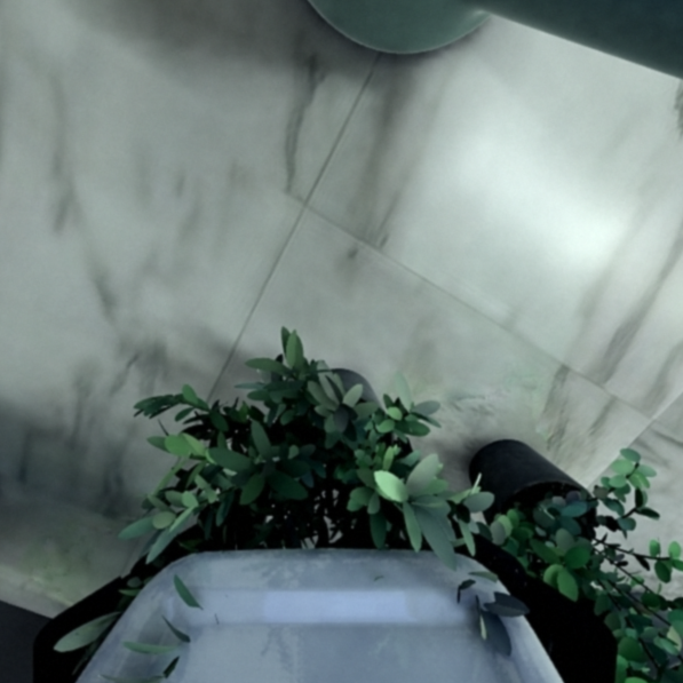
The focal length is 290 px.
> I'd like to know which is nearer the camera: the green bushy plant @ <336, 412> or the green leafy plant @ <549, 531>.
Pretty sure it's the green bushy plant.
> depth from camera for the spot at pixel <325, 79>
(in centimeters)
The depth is 16.1 centimeters.
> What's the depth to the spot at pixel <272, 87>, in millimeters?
Around 162 millimeters.
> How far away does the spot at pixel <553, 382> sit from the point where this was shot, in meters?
I'd estimate 0.214 meters.
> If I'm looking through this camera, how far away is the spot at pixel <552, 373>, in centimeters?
21.2 centimeters, roughly.
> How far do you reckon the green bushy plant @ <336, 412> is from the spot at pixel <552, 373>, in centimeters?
The distance is about 20.0 centimeters.
